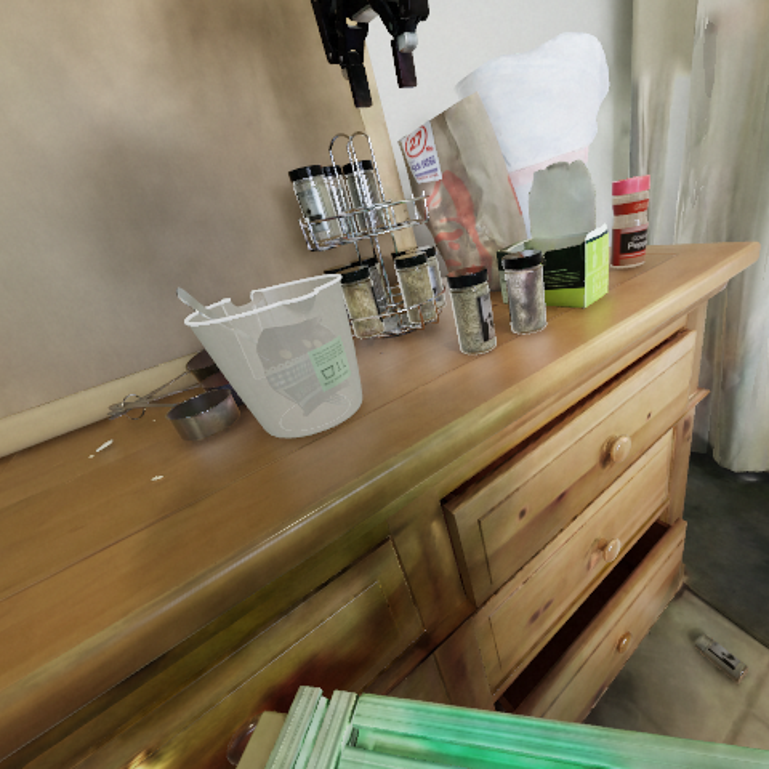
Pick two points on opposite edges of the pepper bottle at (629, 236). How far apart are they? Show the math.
Physical size ≈ 10.9 cm
Opposite edges: (629, 194), (629, 267)
Size in pixels = 267 − 194 = 73 px
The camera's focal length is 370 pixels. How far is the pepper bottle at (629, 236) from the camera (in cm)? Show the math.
Depth = focal length × physical size ÷ size in pixels = 370 × 10.9 ÷ 73 = 55.2 cm
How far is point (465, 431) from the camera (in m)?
0.31
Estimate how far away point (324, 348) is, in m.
0.30
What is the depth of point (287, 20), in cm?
50.9
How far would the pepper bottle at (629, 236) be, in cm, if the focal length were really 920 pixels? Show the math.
Depth = focal length × physical size ÷ size in pixels = 920 × 10.9 ÷ 73 = 137.4 cm
